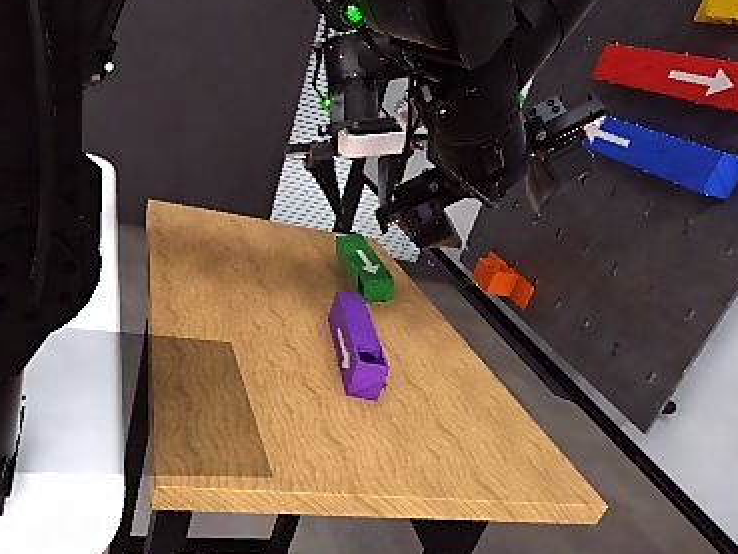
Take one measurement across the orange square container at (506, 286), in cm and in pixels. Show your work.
True size ~ 8.1 cm
Endpoints: (478, 263), (527, 303)
Apparent size = sqrt((527 - 478)**2 + (303 - 263)**2) = 63 px
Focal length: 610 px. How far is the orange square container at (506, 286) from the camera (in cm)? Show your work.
Depth = focal length * true size / apparent size = 610 * 8.1 / 63 = 78.4 cm
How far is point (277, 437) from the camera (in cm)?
43.4
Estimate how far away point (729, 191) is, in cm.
50.4
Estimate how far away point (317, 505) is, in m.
0.397
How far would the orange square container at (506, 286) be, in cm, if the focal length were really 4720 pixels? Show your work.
Depth = focal length * true size / apparent size = 4720 * 8.1 / 63 = 606.9 cm
